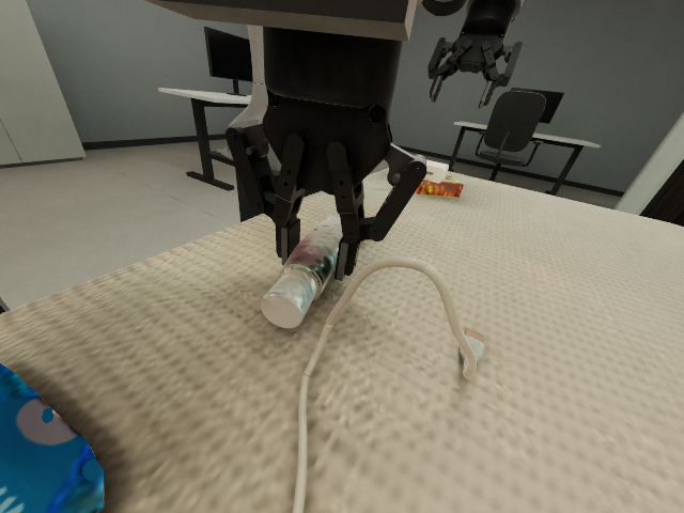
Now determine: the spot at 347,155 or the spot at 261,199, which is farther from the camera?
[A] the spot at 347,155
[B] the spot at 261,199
B
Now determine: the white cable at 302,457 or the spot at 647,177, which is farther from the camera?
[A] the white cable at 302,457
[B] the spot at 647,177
B
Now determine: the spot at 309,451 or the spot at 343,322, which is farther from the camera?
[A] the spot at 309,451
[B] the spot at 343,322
B
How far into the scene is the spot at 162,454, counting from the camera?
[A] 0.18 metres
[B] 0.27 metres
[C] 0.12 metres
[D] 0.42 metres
C
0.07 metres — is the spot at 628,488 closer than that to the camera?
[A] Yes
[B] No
B
